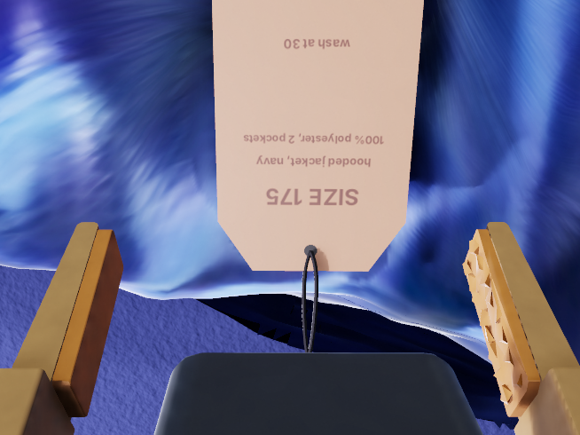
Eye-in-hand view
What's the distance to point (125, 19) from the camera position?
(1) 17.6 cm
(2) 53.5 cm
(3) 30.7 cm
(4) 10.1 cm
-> (1) 17.6 cm
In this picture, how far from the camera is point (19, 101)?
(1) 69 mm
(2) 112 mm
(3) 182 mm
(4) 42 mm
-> (3) 182 mm
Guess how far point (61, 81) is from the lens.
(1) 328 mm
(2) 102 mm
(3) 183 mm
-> (3) 183 mm
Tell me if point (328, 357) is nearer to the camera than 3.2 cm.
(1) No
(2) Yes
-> (1) No
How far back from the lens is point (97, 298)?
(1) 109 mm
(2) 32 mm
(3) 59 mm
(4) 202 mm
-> (1) 109 mm
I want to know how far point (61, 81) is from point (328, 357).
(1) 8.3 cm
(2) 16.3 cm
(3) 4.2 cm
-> (2) 16.3 cm
